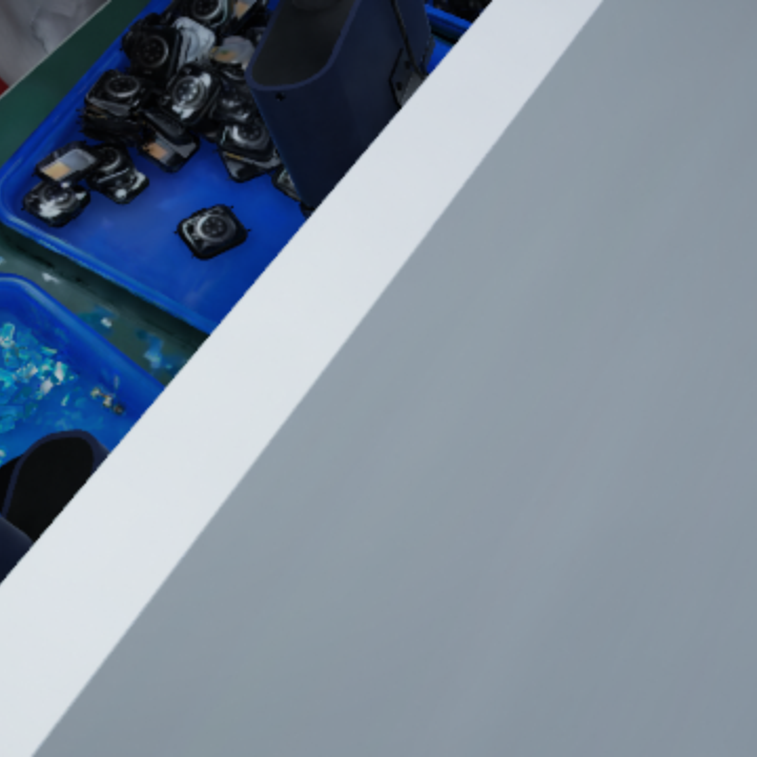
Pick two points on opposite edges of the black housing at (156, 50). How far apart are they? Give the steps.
Real span ≈ 4.0 cm
Endpoints: (146, 79), (165, 27)
Apparent span = √((165 − 146)² + (79 − 27)²) = 55 px
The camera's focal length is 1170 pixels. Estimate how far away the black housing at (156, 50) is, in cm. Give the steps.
Depth = focal length × real span ÷ apparent span = 1170 × 4.0 ÷ 55 = 85.1 cm
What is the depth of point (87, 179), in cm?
81.2
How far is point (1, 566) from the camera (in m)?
0.437
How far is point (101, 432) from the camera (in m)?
0.725
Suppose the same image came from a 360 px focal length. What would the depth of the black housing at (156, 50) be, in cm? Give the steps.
Depth = focal length × real span ÷ apparent span = 360 × 4.0 ÷ 55 = 26.2 cm
